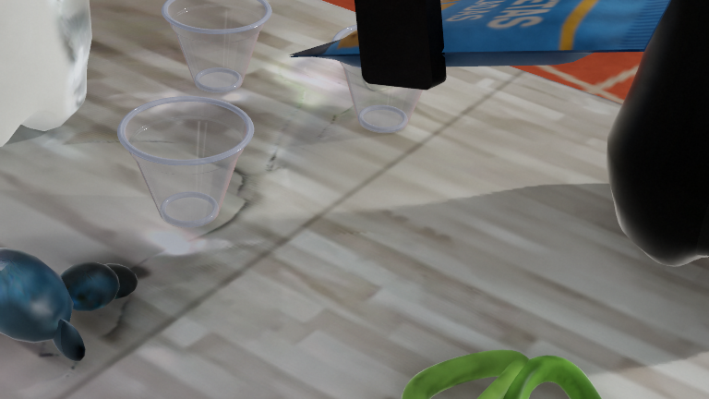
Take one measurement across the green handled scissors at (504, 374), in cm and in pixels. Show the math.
Physical span ≈ 5.6 cm
Edge pixels: (417, 374), (584, 374)
Span in the image = 584 - 417 = 167 px
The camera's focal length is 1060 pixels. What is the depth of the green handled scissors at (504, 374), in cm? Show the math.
Distance = focal length × physical span / span in the image = 1060 × 5.6 / 167 = 35.5 cm
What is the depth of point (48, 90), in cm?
45.1
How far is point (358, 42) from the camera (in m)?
0.27
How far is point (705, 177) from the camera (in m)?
0.37
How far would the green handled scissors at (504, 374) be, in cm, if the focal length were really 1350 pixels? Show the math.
Distance = focal length × physical span / span in the image = 1350 × 5.6 / 167 = 45.3 cm
